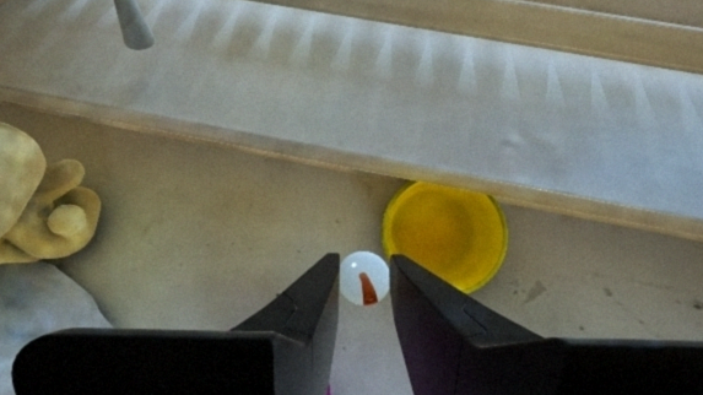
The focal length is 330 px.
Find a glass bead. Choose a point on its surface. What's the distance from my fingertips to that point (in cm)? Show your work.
Where the fingertips would meet: pixel (361, 270), depth: about 11.0 cm
Glass bead: pixel (369, 277), depth: about 10.6 cm
Forward = object depth - fingertip depth = 10.6 - 11.0 = -0.4 cm
Right of the fingertips: about 0.3 cm
Down from the fingertips: about 0.2 cm
Total distance = sqrt(forward^2 + right^2 + down^2) = sqrt((-0.4)^2 + 0.3^2 + 0.2^2) = 0.5 cm
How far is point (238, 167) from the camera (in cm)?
21.7
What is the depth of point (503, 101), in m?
0.153
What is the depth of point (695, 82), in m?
0.161
